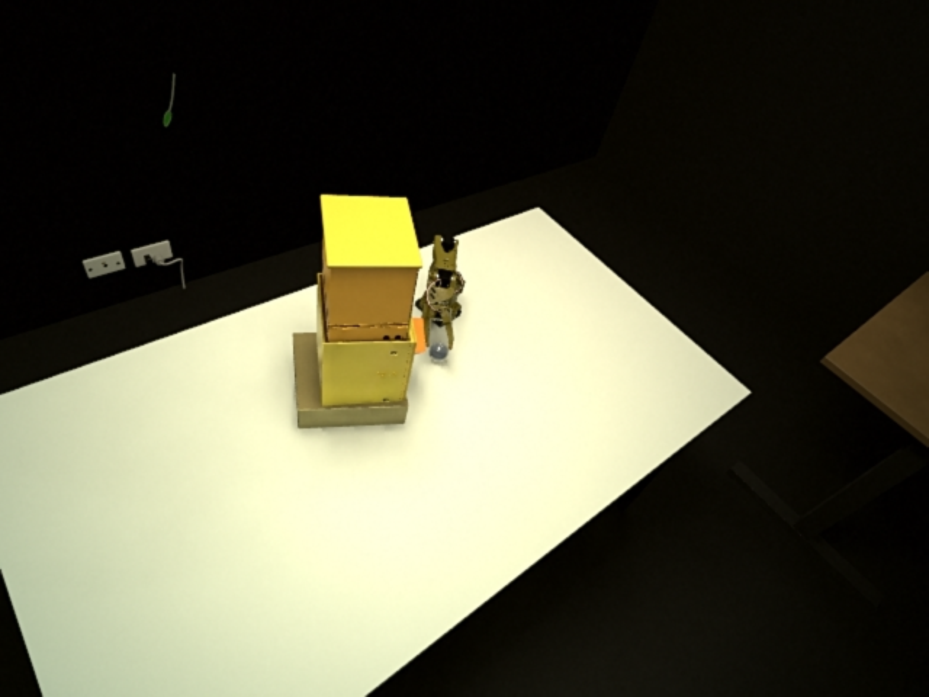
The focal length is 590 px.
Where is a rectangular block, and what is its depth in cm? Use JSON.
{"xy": [302, 341], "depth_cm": 134.9}
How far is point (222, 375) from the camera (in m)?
1.335
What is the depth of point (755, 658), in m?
1.917
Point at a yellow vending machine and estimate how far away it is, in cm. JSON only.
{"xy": [360, 310], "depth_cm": 105.9}
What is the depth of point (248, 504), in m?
1.157
